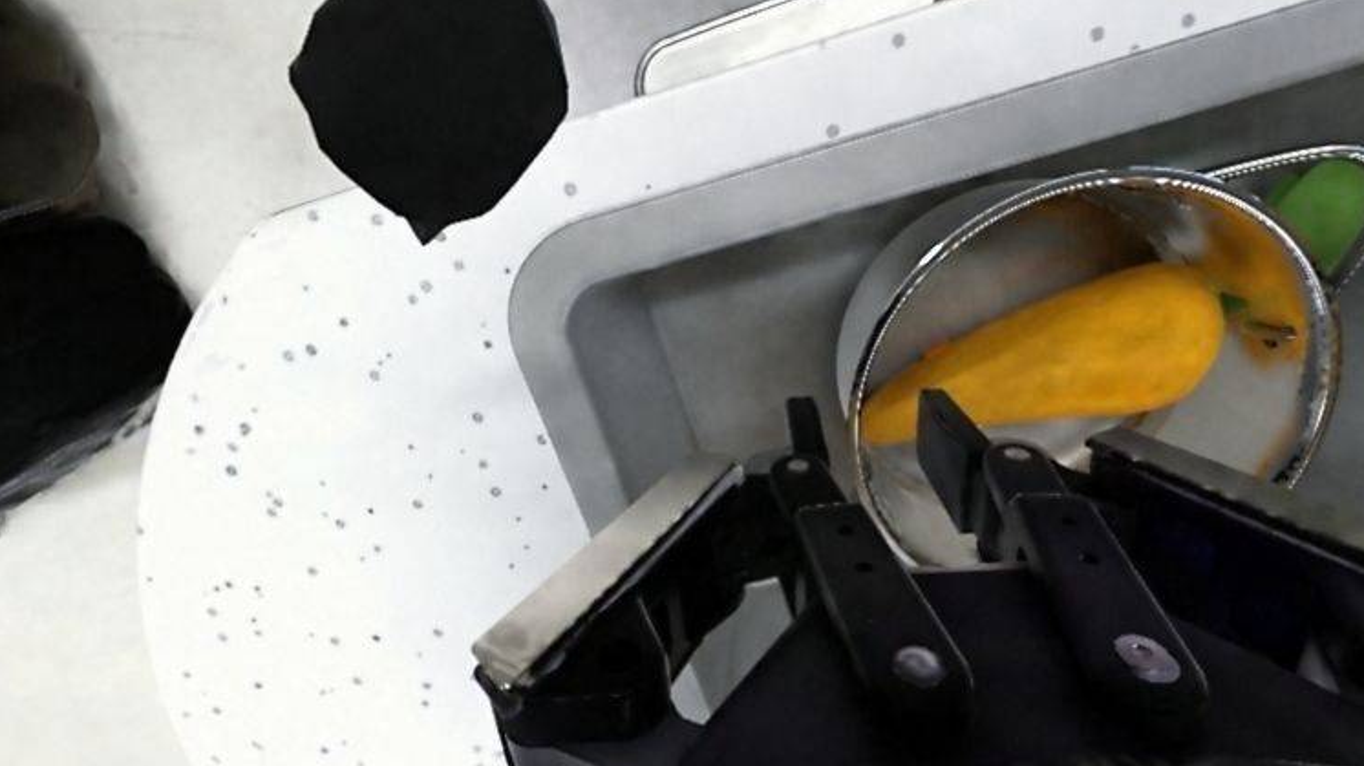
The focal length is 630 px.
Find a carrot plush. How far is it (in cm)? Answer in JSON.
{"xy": [1107, 361], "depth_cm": 18.3}
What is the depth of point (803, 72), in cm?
13.7
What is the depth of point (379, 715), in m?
0.20
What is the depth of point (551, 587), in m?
0.09
